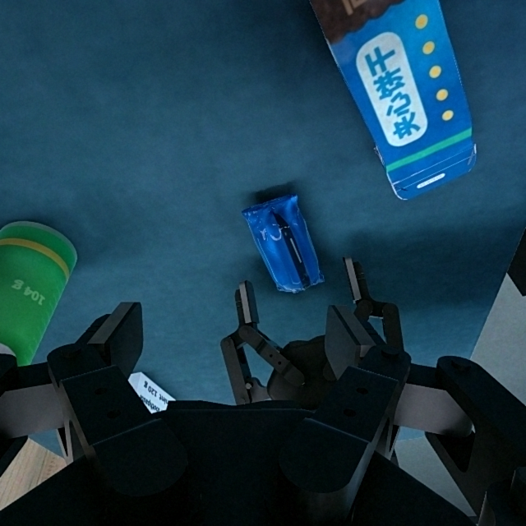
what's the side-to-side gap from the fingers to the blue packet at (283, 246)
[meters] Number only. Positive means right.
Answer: +0.035
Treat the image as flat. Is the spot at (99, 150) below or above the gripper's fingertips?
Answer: above
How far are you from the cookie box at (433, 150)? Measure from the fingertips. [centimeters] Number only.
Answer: 16.5
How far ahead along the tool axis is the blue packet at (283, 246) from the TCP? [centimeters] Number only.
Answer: 13.8
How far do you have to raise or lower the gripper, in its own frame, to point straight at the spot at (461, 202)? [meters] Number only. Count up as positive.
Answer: +0.028
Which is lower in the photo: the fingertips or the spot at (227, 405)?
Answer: the spot at (227, 405)
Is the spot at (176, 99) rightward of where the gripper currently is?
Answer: no
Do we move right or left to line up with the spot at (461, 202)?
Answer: right
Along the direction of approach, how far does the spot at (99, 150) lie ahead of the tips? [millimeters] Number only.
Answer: 151
